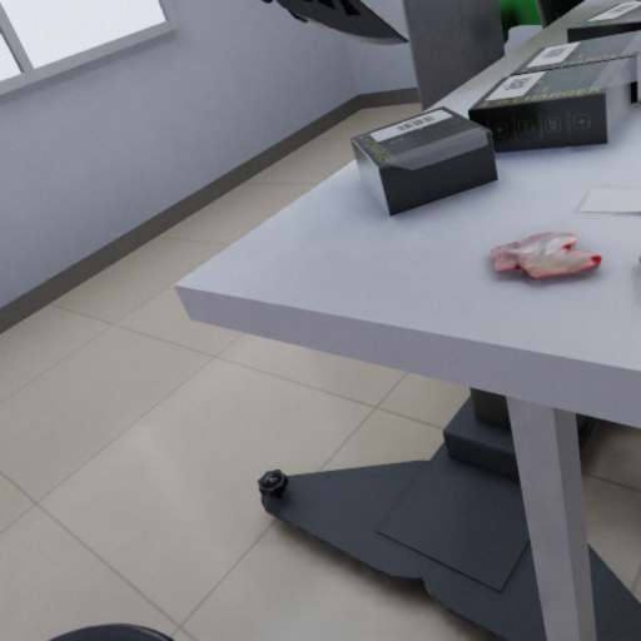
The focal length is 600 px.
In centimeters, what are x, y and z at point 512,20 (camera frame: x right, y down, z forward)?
(46.0, -71.8, 142.6)

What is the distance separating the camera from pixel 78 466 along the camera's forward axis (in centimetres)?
169.6

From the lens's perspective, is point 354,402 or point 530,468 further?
point 354,402

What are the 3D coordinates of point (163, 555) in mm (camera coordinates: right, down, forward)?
(-350, 524, 1328)

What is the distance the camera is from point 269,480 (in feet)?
4.148

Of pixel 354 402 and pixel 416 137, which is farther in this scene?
pixel 354 402

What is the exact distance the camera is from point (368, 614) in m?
1.072

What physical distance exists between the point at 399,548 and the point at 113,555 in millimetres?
690

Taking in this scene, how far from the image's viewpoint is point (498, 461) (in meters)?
1.145

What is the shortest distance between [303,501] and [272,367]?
62.3 cm

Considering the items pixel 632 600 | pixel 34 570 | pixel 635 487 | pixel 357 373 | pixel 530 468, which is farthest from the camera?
pixel 357 373

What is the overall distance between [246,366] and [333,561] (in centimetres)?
81.5

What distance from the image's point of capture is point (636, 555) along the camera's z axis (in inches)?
40.19

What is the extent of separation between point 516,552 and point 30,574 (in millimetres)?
1101

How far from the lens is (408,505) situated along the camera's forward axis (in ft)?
3.861

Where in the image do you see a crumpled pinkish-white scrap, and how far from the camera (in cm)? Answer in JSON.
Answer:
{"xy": [532, 254], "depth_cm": 28.6}

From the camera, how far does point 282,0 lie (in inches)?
10.55

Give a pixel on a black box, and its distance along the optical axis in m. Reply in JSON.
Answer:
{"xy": [604, 51], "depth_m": 0.441}

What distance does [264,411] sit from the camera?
5.441ft

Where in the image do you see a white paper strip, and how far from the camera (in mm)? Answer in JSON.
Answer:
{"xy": [615, 199], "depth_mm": 317}
